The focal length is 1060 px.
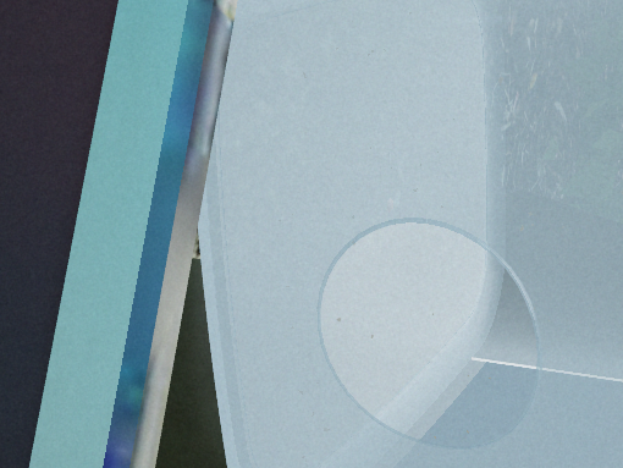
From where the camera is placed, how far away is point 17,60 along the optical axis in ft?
0.871

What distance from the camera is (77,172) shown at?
0.252 m

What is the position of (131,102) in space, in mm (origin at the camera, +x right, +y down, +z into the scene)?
(-40, -29, 248)

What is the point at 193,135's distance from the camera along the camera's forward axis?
0.244 meters

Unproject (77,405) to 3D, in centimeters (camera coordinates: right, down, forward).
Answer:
(-5.0, 3.7, 23.6)

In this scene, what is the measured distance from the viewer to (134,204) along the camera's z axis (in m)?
0.242

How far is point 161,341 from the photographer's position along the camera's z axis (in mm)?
237

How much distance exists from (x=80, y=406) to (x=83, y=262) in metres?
0.032

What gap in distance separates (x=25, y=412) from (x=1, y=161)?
0.196 feet

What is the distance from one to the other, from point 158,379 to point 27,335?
0.108 feet

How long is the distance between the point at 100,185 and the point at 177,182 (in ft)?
0.062

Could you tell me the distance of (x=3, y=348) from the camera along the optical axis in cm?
24.9

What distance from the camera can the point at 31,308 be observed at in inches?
9.77

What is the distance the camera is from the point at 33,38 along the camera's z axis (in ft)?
0.870

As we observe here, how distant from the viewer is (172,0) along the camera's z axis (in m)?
0.250

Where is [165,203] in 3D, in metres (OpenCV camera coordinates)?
(-0.032, -0.006, 0.240)

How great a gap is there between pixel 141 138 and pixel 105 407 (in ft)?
0.197

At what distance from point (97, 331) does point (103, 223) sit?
0.024m
